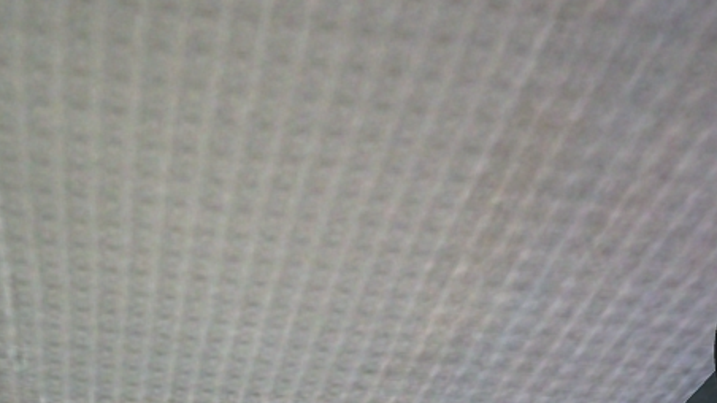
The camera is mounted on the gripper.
Checking: how far is the point at (208, 219) from my camera right now?
Answer: 30.1 centimeters.
Checking: how far is the point at (173, 95) from my camera right now?
Answer: 26.1 centimeters.
Checking: how far is the point at (80, 249) from my camera right now?
Answer: 31.3 centimeters.
Checking: how far is the point at (86, 362) from my camera right now?
Answer: 36.5 centimeters.
Checking: how far is the point at (575, 229) from my camera right now?
Answer: 30.6 centimeters.
